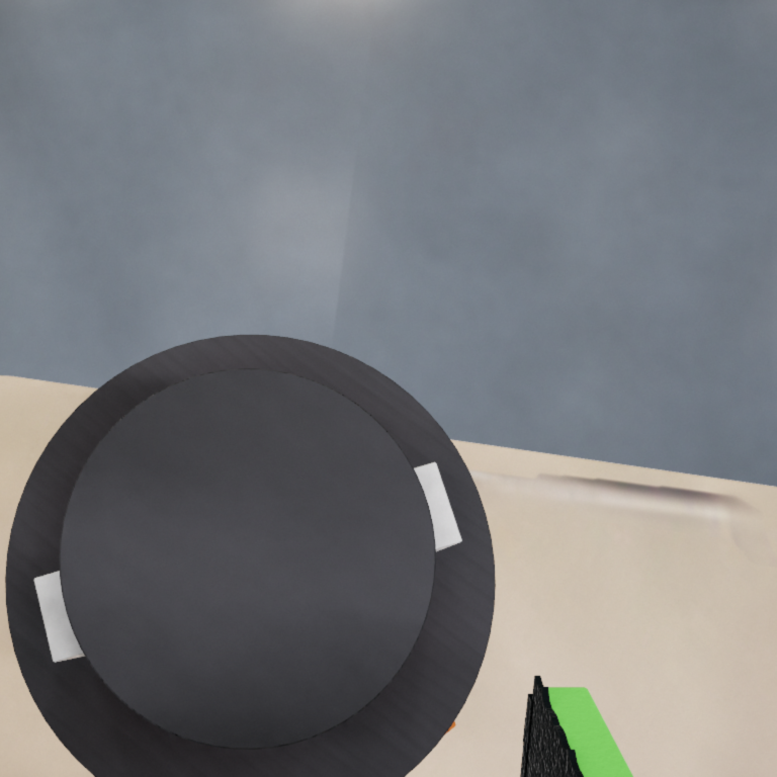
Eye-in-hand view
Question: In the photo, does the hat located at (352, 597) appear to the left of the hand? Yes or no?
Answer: No

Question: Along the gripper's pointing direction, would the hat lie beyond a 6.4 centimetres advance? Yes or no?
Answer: No

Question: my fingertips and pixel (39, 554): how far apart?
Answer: 11.3 centimetres

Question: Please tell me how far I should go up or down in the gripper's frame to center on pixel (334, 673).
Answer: 1.2 centimetres down

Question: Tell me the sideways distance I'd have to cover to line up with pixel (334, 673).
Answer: 1.8 centimetres to the right

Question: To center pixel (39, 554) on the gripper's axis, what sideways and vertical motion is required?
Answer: 5.1 centimetres to the left, 2.6 centimetres down

